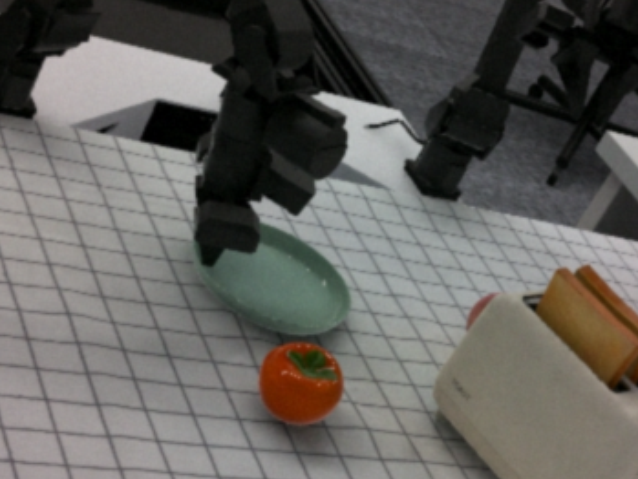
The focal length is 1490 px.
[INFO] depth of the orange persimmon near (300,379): 1.4 meters
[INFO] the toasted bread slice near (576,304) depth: 1.4 meters
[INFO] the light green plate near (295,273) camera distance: 1.6 meters
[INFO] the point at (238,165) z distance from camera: 1.5 meters
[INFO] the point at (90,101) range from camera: 1.8 meters
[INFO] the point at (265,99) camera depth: 1.4 meters
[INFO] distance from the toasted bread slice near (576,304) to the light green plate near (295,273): 0.3 meters
